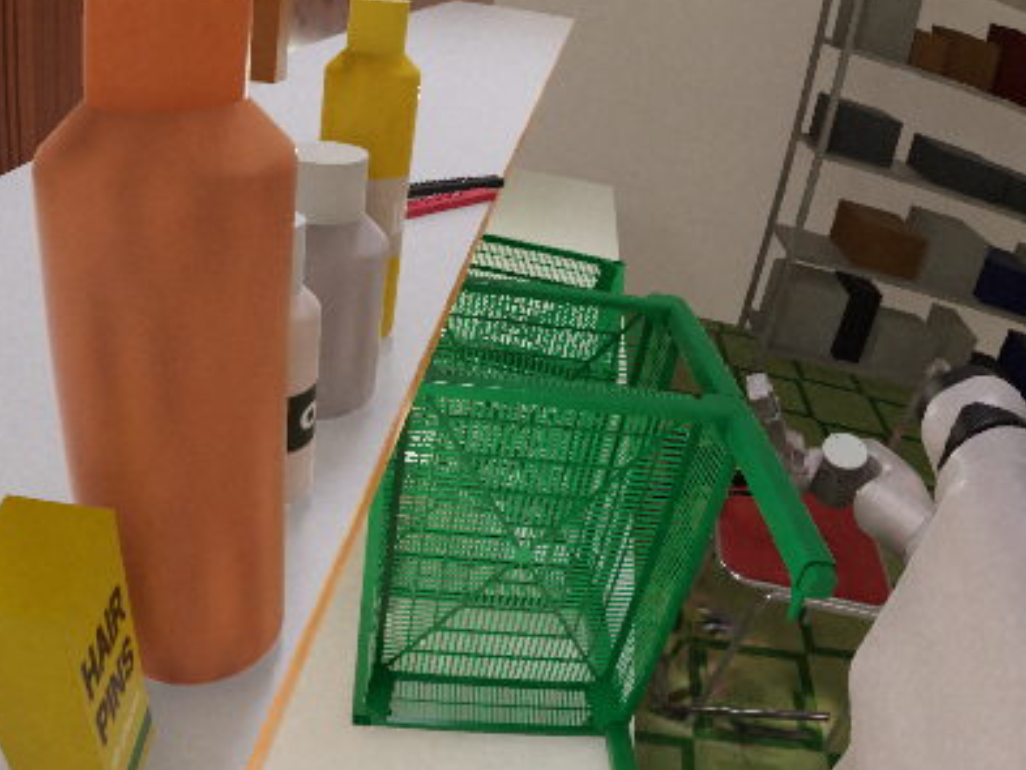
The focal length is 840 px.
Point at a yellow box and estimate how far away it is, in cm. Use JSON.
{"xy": [48, 572], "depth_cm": 12.4}
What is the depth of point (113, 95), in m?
0.121
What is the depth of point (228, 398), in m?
0.148
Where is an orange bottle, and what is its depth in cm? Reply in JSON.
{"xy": [165, 69], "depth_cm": 11.9}
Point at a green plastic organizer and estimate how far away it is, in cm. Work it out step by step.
Location: (664, 309)
Endpoints: (456, 730), (630, 295)
Span in pixels = √((630 − 456)² + (730 − 295)²) = 469 px
Real span ≈ 46.0 cm
Depth = focal length × real span ÷ span in pixels = 840 × 46.0 ÷ 469 = 82.4 cm
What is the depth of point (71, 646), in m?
0.122
